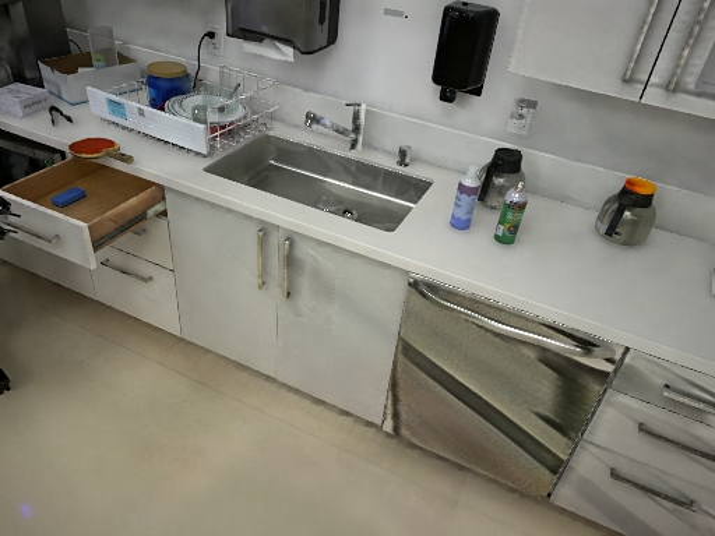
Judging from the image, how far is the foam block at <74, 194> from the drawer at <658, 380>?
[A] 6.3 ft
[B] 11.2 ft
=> A
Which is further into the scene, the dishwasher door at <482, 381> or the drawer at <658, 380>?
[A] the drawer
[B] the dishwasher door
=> B
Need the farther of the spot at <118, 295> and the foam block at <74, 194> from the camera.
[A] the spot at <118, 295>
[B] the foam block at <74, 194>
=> A
